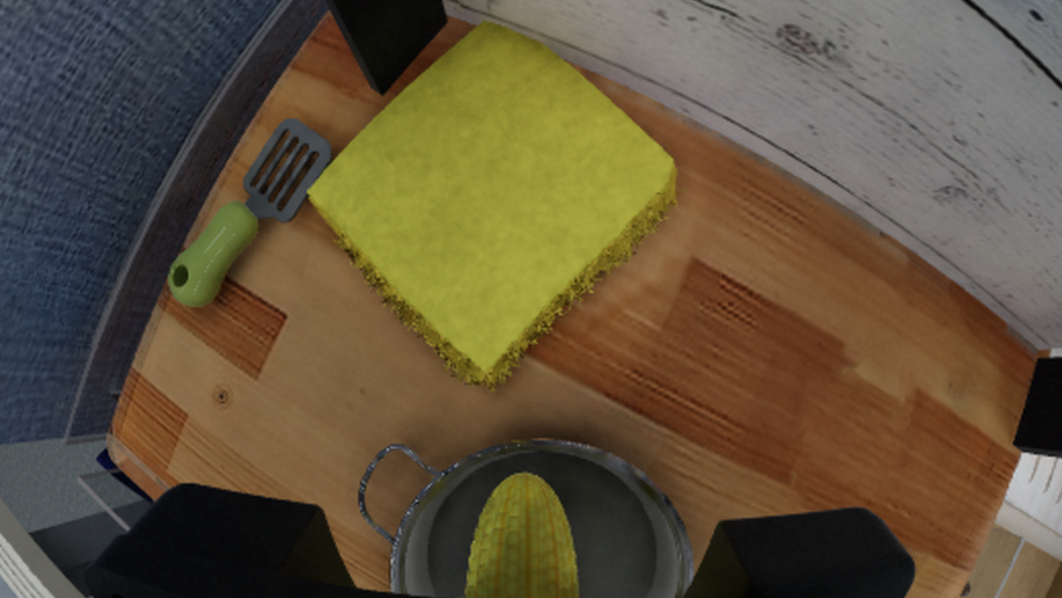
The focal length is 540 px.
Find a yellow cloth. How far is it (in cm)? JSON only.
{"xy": [502, 177], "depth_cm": 19.2}
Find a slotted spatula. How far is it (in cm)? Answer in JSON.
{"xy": [211, 248], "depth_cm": 18.2}
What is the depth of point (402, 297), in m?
0.190
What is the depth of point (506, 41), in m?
0.198
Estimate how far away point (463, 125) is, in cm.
19.4
